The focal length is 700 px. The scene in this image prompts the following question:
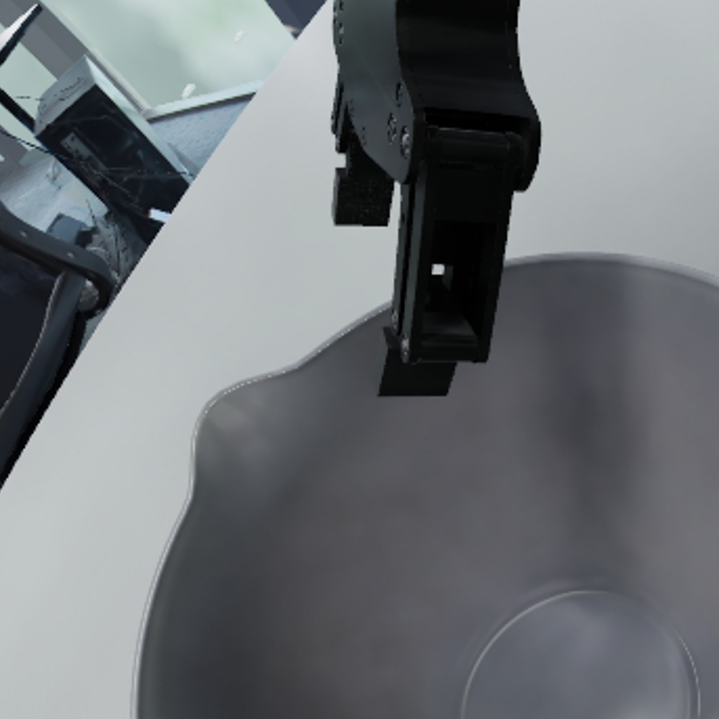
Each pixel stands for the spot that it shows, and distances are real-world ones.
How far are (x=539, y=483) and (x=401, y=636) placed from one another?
3.15 inches

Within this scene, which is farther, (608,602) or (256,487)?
(608,602)

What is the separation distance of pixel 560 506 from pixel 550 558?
0.079 ft

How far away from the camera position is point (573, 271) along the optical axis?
0.197 meters

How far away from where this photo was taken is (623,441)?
0.237 metres

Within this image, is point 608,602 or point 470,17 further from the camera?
point 608,602

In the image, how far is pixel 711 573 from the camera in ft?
0.729

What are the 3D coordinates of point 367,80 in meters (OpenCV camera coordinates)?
(0.004, -0.063, 0.151)

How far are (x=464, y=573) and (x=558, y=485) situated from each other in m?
0.052

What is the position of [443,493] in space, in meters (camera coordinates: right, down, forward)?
(0.033, 0.050, 0.263)

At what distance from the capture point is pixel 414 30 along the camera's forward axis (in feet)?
0.413

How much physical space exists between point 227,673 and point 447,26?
7.53 inches

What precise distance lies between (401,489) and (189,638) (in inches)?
3.87

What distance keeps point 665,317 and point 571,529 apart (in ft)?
0.349

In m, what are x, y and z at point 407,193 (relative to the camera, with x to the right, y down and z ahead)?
(0.010, -0.033, 0.139)

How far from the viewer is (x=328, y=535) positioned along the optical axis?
0.247m

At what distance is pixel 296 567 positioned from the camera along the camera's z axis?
0.783 feet

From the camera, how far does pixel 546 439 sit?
0.251 meters

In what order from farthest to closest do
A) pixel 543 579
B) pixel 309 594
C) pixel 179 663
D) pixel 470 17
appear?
pixel 543 579
pixel 309 594
pixel 179 663
pixel 470 17

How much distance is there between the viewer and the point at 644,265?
0.595ft

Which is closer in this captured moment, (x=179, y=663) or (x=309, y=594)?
(x=179, y=663)

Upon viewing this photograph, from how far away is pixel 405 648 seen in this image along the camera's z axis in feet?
0.847

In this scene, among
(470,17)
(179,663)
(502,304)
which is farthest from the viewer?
(502,304)
